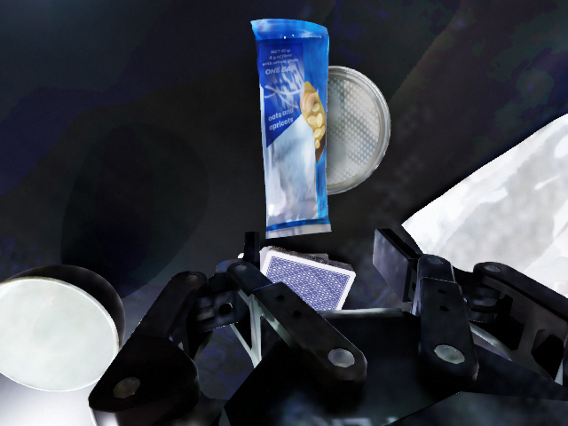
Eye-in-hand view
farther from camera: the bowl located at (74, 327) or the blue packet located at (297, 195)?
the bowl

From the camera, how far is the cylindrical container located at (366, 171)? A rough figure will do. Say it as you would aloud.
twenty-three centimetres

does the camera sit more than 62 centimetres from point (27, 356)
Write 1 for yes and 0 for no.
0

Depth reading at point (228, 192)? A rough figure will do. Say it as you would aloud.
twenty-eight centimetres

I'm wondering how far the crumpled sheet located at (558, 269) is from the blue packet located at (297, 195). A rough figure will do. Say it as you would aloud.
thirty centimetres

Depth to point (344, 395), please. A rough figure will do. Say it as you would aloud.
seven centimetres

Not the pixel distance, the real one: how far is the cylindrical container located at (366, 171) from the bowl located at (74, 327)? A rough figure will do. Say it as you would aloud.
thirty-one centimetres

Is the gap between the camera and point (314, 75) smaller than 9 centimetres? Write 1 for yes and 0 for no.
0

